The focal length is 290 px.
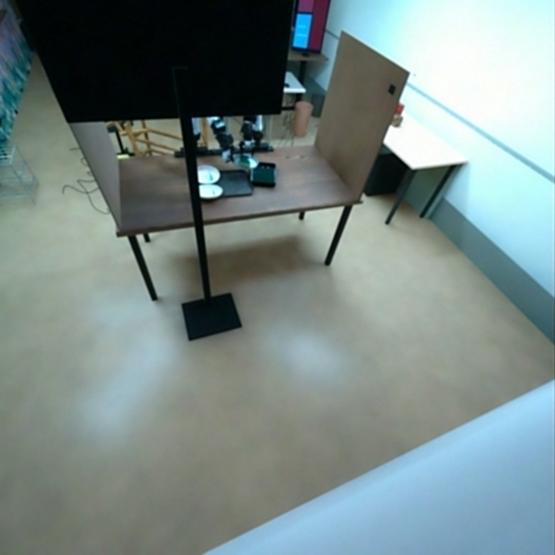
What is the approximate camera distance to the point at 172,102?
1.188 meters

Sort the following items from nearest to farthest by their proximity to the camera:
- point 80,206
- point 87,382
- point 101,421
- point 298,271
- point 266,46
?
point 266,46, point 101,421, point 87,382, point 298,271, point 80,206

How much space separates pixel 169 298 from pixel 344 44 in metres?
2.187

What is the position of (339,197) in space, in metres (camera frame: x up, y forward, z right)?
(0.581, 2.154, 0.452)

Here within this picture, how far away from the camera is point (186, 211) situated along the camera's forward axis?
187.0 cm

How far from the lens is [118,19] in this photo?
3.135 ft

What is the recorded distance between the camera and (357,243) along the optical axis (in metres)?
3.007

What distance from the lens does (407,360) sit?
224.4 cm

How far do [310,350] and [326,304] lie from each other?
0.457 m

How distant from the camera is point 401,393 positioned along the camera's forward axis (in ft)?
6.824

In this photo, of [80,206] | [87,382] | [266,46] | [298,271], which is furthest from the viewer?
[80,206]

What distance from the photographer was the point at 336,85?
2.130 meters

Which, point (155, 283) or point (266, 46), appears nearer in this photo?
point (266, 46)

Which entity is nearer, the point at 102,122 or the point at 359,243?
the point at 102,122

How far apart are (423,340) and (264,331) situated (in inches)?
50.60

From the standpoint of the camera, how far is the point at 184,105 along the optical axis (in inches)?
46.61

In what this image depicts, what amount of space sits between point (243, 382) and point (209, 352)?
33.1 cm

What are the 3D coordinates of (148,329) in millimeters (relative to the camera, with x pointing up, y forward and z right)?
(-380, 2164, -944)

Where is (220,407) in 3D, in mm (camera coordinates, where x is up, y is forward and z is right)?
(-831, 1887, -362)

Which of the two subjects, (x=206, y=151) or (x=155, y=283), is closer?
(x=206, y=151)

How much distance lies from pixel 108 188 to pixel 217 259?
114.8 centimetres

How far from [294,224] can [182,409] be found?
200.5 centimetres

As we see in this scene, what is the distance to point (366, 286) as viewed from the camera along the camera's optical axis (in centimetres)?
265.9
